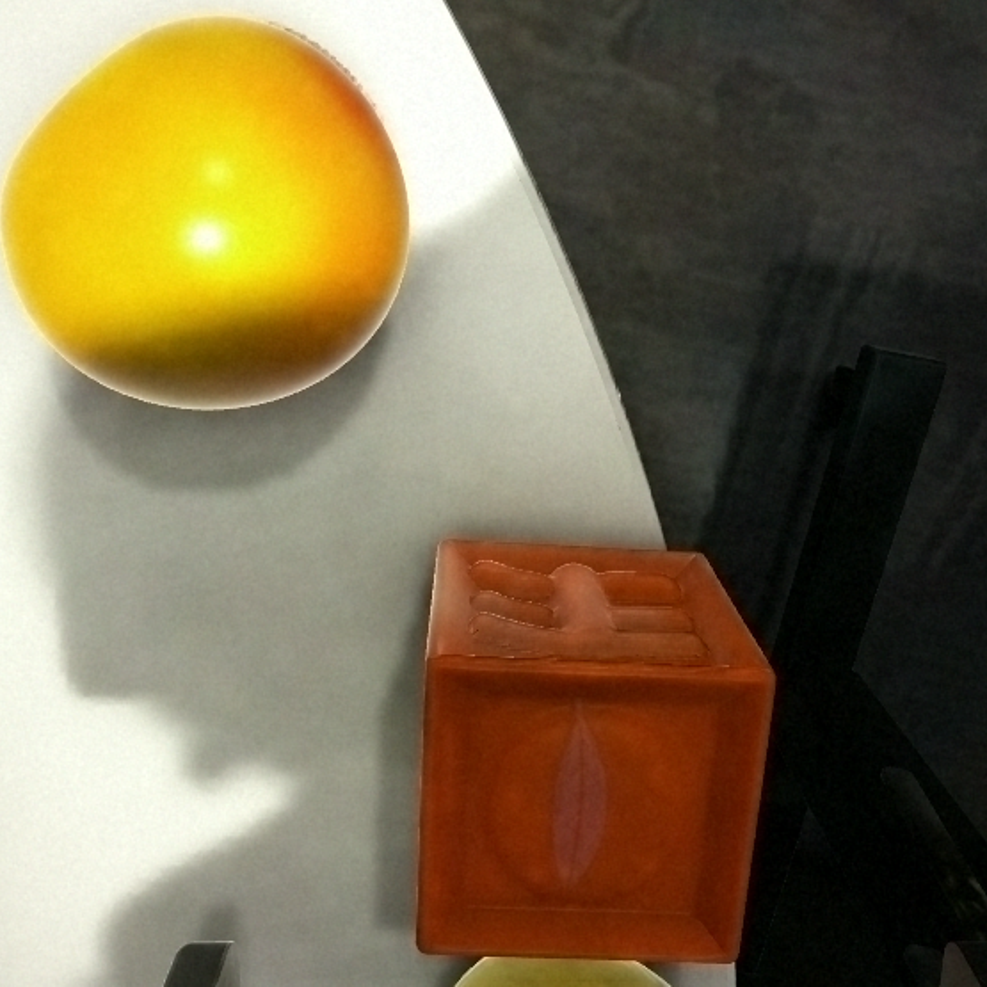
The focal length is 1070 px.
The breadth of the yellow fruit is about 0.06 meters.
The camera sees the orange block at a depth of 0.17 meters.
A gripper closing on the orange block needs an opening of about 0.05 meters.
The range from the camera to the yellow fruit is 0.14 meters.
